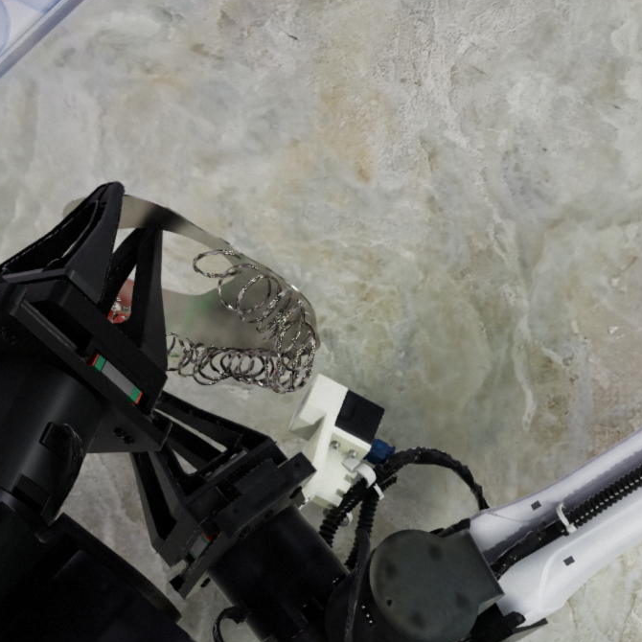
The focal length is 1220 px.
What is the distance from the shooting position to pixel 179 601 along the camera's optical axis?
84.2 centimetres

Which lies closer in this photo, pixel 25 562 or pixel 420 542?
pixel 25 562

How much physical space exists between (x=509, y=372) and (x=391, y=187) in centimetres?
18.1

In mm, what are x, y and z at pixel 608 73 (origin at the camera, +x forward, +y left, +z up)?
(1048, -247, 212)

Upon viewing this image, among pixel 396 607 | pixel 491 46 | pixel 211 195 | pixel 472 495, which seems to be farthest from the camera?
pixel 491 46

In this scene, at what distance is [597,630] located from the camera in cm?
84.9

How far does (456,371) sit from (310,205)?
0.588 feet

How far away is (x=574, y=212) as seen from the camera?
0.99 metres

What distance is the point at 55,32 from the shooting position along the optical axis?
3.399 ft

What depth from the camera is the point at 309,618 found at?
63.6 centimetres

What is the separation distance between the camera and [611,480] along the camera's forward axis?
0.62 m

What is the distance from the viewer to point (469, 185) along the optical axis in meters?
0.99

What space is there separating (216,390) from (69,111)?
27.4 centimetres

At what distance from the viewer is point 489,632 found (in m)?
0.65

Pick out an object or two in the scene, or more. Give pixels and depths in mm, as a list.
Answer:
- key holder plate (264, 313): 534 mm

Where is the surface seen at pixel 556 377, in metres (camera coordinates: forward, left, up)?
(0.927, -0.179, -0.043)

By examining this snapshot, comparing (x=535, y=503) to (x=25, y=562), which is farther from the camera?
(x=535, y=503)

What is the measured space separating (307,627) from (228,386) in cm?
31.0
